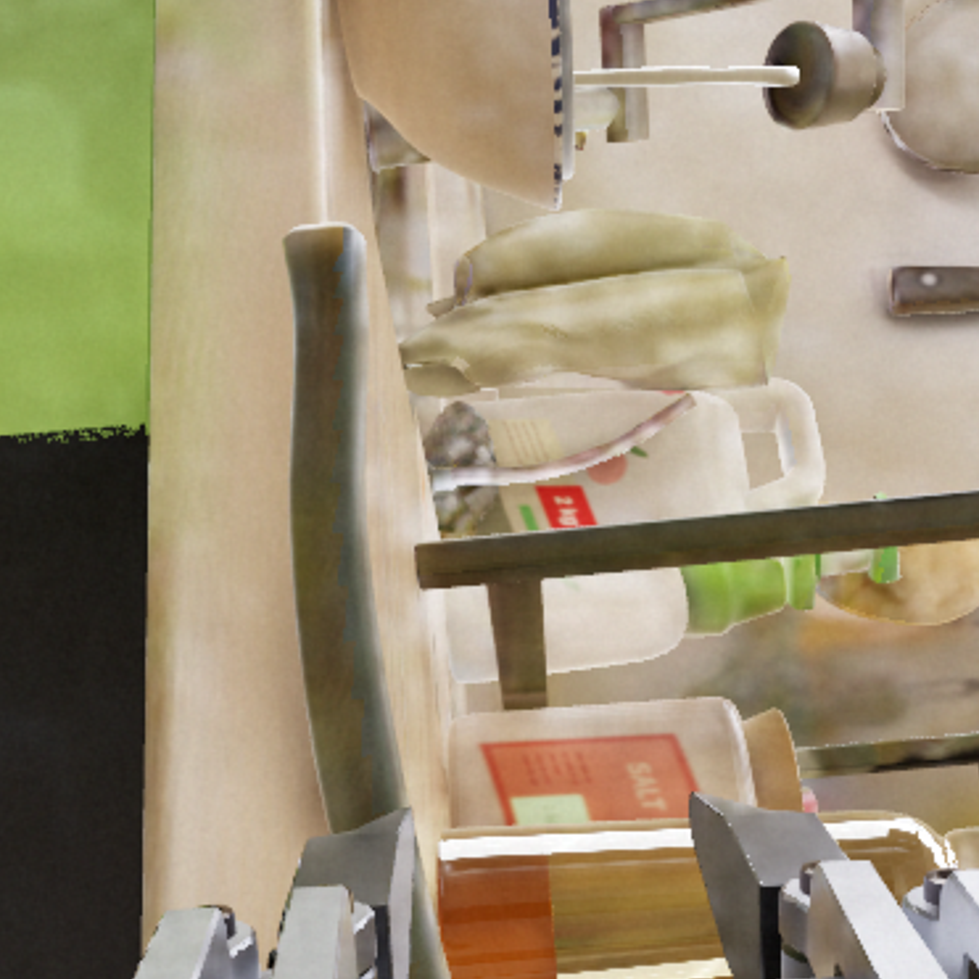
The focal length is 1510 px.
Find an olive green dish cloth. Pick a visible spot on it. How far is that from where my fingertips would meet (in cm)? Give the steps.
Where the fingertips would meet: at (551, 817), depth: about 23.4 cm
Olive green dish cloth: at (629, 310), depth: about 79.5 cm
Ahead = object depth - fingertip depth = 79.5 - 23.4 = 56.1 cm
Right of the fingertips: about 6.9 cm
Down from the fingertips: about -21.2 cm
Total distance = sqrt(ahead^2 + right^2 + down^2) = sqrt(56.1^2 + 6.9^2 + (-21.2)^2) = 60.4 cm
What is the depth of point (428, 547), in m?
0.573
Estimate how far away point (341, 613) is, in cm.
26.1
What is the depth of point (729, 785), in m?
0.638
